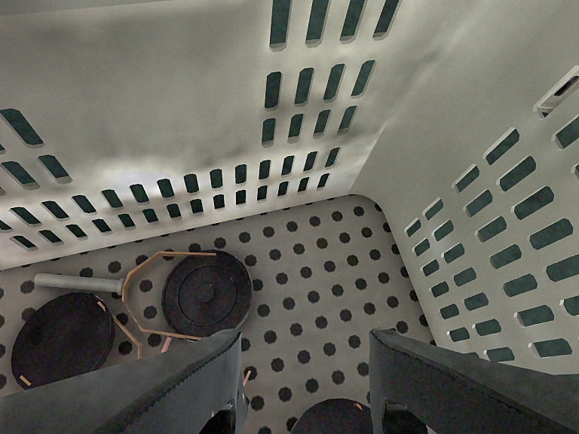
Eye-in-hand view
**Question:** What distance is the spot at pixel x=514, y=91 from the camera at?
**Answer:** 19 cm.

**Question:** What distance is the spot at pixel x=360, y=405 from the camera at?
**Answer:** 23 cm.

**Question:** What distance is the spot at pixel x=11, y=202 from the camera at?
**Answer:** 22 cm.

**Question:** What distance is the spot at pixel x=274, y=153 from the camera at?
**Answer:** 25 cm.

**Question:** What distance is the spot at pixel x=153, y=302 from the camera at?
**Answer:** 29 cm.

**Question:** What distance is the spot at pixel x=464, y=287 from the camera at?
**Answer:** 25 cm.

